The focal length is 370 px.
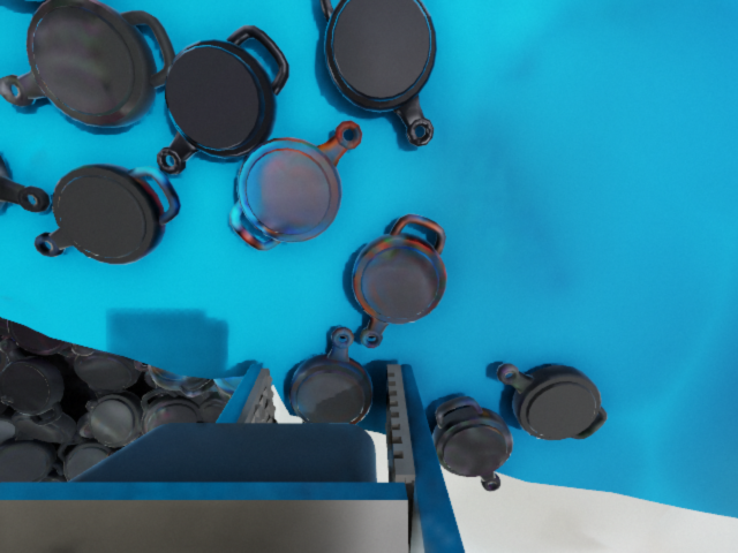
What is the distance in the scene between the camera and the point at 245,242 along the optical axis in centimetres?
10.3

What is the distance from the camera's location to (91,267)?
4.16 inches

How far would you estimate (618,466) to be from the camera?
0.439 ft

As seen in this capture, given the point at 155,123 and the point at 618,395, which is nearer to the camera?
the point at 155,123

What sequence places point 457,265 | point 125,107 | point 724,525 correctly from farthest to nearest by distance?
point 724,525, point 457,265, point 125,107

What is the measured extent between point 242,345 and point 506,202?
0.09m

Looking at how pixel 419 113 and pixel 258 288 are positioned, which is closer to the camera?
pixel 419 113

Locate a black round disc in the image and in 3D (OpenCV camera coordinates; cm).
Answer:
(383, 42), at (0.3, -4.9, 7.7)

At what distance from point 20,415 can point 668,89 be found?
0.869ft

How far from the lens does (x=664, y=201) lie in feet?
0.33

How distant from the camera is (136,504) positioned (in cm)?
2.1

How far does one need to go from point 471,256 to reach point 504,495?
235 mm

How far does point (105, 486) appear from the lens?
2.2 cm

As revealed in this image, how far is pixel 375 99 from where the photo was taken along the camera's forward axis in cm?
8.2

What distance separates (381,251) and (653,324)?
8.7cm

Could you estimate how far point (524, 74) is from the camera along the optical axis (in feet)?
0.29

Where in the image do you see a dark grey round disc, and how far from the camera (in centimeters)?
(346,394), 11.2 centimeters

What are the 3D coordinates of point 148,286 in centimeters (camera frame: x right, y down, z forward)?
(-6.4, 0.3, 10.8)

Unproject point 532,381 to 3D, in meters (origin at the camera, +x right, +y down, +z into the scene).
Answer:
(0.050, 0.032, 0.114)
